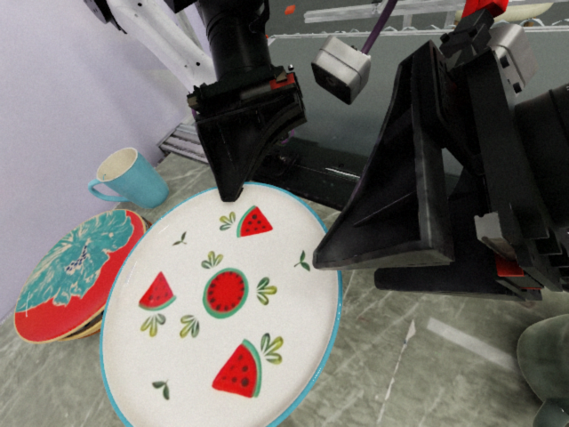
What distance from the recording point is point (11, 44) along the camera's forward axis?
386mm

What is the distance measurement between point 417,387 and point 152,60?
2.535ft

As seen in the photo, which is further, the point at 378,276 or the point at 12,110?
the point at 12,110

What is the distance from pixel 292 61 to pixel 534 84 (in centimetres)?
53.4

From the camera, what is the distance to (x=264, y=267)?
0.21 meters

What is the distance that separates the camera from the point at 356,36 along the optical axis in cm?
66.6

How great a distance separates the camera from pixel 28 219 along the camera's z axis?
18.69 inches

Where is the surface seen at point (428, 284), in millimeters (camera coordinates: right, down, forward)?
(92, 45, 151)

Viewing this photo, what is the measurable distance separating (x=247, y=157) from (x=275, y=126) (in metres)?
0.04

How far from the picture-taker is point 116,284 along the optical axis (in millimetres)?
219

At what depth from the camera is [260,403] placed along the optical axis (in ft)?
0.50

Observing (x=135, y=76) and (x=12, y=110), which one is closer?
(x=12, y=110)

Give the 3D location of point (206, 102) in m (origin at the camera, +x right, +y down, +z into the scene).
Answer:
(-0.071, -0.101, 0.217)

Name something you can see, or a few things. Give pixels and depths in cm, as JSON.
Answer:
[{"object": "light blue mug", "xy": [128, 177], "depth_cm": 41.6}]

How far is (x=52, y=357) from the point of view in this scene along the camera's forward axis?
37.1cm

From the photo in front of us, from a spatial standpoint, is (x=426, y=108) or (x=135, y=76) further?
(x=135, y=76)

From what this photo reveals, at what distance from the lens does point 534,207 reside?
7.5 cm

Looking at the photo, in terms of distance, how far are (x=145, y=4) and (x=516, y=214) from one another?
1.652 feet
